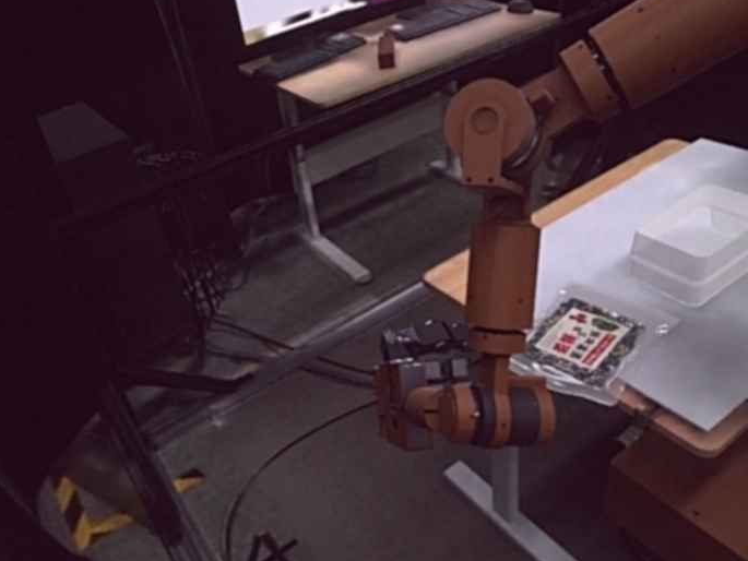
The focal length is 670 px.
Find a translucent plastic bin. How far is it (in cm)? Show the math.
Pixel: (701, 239)
Endpoints: (670, 206), (722, 289)
Span in the image = sqrt((722 - 670)^2 + (289 - 206)^2) = 98 px
Actual span ≈ 16.7 cm
Distance = focal length * actual span / span in the image = 670 * 16.7 / 98 = 114.2 cm
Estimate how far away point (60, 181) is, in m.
1.77
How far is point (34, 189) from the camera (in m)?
1.75
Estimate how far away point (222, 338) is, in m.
2.29
